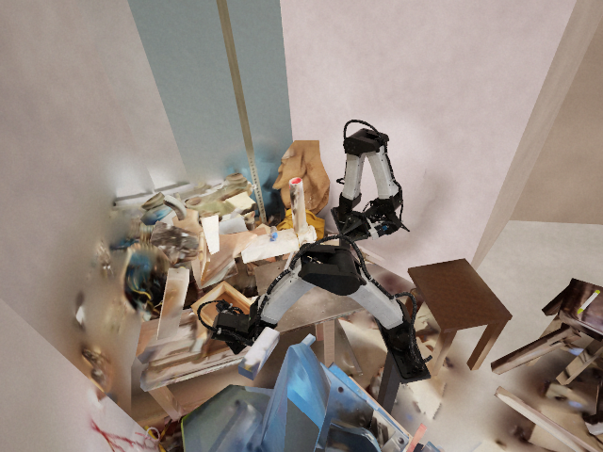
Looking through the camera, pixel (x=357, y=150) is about 103 centimeters away.
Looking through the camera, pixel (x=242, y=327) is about 77 centimeters away.
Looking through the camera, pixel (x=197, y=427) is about 47 centimeters away.
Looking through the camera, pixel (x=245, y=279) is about 163 centimeters away.
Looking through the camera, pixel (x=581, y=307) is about 90 centimeters away.
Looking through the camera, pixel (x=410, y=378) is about 80 centimeters away.
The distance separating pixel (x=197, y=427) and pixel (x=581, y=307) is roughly 107 centimeters.
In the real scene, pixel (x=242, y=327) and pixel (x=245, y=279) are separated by 88 centimeters, point to point.
